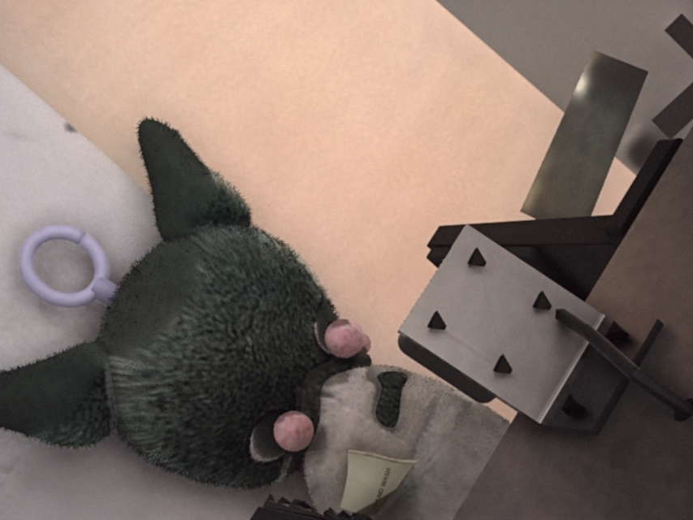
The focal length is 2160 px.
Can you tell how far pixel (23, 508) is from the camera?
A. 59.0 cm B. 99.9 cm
A.

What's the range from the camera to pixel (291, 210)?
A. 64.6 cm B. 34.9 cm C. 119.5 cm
A.

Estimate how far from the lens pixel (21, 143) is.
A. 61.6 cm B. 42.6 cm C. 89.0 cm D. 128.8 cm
A.

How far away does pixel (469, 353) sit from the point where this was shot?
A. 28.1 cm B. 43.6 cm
B.

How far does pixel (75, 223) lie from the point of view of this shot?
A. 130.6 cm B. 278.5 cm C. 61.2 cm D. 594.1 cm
C.

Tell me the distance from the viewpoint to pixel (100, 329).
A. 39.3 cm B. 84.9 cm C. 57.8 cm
C.

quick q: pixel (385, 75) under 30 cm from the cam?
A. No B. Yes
A.

